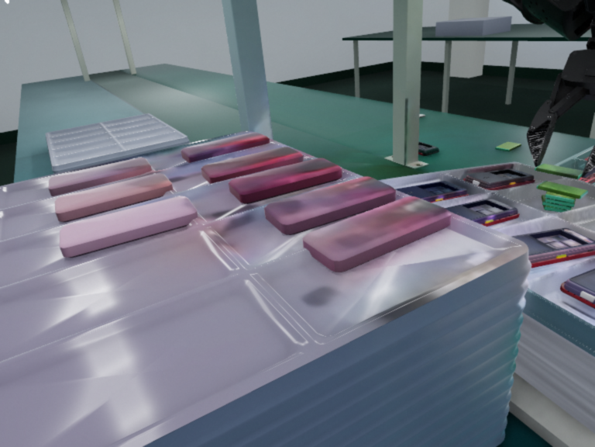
[INFO] the metal post at pixel column 410, row 36 range from camera: 87 cm
[INFO] nearer item, the green battery at pixel column 571, row 174 vs the pink phone at pixel column 166, row 219: the pink phone
[INFO] the spot at column 407, row 224-the spot at column 147, row 104 closer to camera: the spot at column 407, row 224
